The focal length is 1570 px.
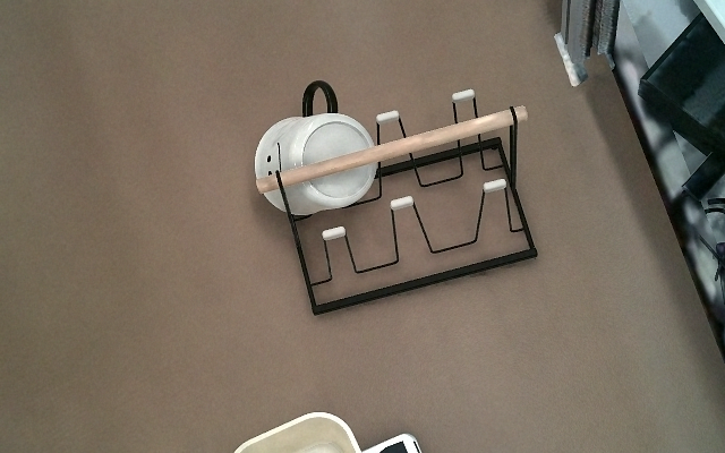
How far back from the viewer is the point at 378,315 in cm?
154.4

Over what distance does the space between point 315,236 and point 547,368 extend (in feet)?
0.88

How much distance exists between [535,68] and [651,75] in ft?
0.41

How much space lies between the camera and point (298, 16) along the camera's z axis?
167.9 cm

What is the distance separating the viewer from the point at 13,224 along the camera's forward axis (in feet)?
5.28

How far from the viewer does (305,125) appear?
144.4 centimetres

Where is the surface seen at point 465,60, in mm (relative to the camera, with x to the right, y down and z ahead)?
(107, -174, 1645)

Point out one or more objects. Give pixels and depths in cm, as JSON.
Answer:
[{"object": "black wire cup rack", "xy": [361, 246], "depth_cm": 156.9}]

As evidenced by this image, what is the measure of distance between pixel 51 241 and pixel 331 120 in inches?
13.55

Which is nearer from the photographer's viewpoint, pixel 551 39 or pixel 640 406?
pixel 640 406

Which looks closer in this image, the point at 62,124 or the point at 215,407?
the point at 215,407

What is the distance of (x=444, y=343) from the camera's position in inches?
60.18

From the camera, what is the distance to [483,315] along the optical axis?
153.7 cm

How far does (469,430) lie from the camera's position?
1.49 metres

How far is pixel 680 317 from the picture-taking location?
4.966 feet

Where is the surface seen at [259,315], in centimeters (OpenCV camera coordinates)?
(-10.1, 8.8, 155.3)

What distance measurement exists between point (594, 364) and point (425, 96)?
333 millimetres
